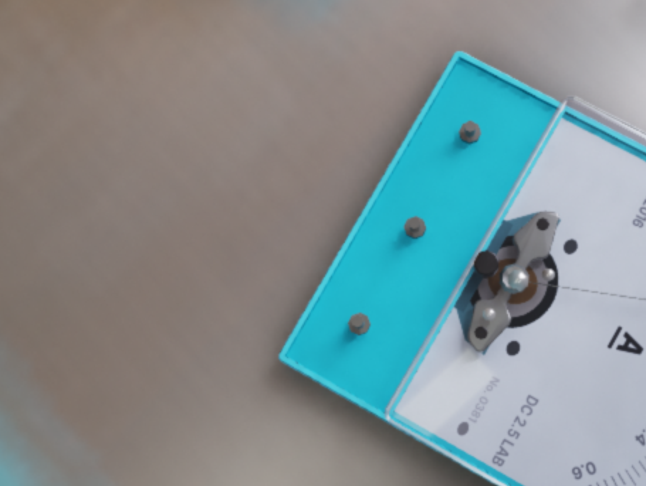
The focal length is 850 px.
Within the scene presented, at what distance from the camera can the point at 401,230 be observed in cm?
22.4

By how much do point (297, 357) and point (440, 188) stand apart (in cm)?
5.8

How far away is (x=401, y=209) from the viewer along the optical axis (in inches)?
8.88

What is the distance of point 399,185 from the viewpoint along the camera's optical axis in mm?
227

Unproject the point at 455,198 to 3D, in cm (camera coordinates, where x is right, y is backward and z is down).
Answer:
(3.5, -22.4, -1.1)

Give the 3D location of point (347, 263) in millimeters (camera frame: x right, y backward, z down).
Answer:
(7, -224, 6)

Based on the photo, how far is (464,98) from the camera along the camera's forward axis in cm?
23.0

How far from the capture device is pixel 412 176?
0.227 m

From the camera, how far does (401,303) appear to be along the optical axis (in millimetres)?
220

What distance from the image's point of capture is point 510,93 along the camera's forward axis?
22.8cm

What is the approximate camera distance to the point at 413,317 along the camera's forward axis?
21.8 centimetres

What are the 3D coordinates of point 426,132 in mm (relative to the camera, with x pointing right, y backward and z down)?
(28, -229, -28)

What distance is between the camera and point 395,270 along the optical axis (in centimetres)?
22.2
